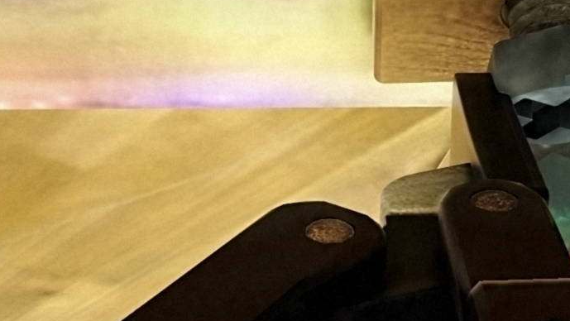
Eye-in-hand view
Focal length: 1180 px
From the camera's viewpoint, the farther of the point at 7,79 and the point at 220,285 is the point at 7,79.
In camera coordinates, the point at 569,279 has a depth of 0.107 m.
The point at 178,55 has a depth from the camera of 0.199 m.
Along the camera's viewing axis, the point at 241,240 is 0.122 m out.
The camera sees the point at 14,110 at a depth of 0.449 m.
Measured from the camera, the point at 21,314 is 0.637 m away.
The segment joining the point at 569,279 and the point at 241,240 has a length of 0.034 m.
